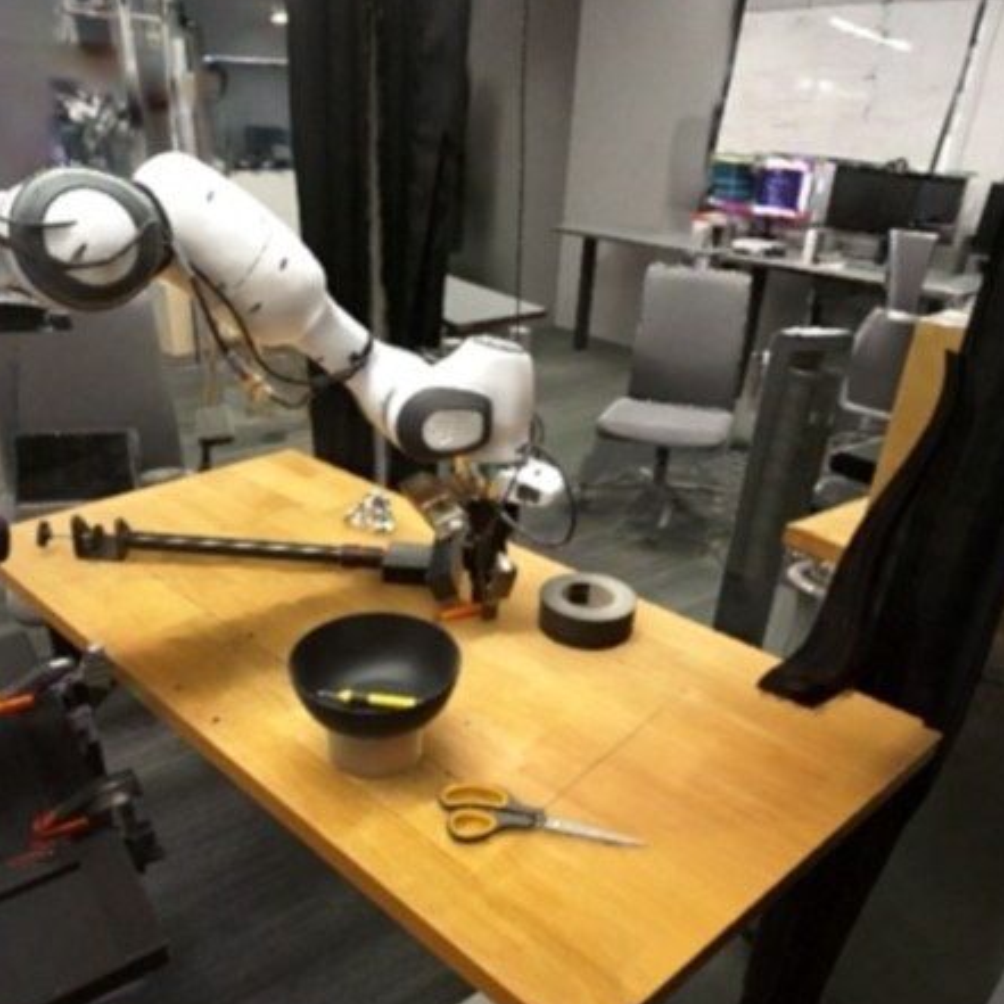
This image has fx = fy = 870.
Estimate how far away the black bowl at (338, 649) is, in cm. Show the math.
Physical size ≈ 16.6 cm
Edge pixels: (289, 677), (457, 677)
Size in pixels = 457 − 289 = 168 px
Distance = focal length × physical size / size in pixels = 870 × 16.6 / 168 = 86.0 cm
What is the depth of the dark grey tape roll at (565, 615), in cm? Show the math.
Physical size ≈ 12.2 cm
Edge pixels: (537, 612), (634, 612)
Size in pixels = 634 − 537 = 97 px
Distance = focal length × physical size / size in pixels = 870 × 12.2 / 97 = 109.4 cm
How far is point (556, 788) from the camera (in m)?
0.865
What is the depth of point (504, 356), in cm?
95.5
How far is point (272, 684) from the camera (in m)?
1.001
